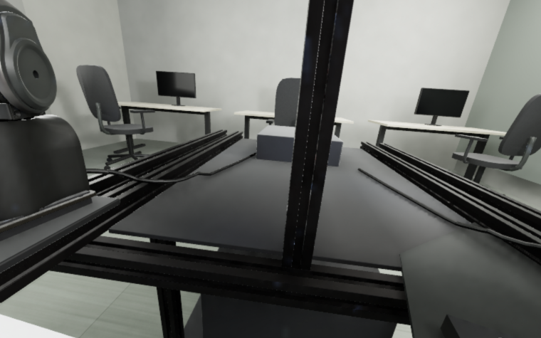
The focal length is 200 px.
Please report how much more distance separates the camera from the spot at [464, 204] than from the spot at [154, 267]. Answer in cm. 13 centimeters
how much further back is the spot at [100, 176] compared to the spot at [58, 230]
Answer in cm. 15 centimeters
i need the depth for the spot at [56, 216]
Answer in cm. 20 centimeters
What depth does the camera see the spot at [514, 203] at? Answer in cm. 34 centimeters
